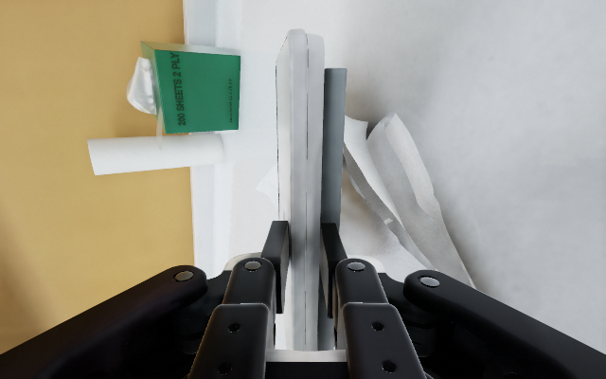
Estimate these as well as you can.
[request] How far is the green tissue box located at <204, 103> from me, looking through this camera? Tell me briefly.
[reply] Close to 17 in.
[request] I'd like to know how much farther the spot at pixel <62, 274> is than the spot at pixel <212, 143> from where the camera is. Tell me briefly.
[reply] Roughly 3 in.
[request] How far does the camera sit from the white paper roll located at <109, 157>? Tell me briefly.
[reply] Approximately 18 in.
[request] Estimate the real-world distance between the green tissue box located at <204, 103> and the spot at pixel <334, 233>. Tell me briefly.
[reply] About 15 in, straight-line.
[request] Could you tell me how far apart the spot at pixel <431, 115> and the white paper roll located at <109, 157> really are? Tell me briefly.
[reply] 19 in
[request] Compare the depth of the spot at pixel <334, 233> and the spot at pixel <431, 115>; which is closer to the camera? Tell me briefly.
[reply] Closer: the spot at pixel <334, 233>
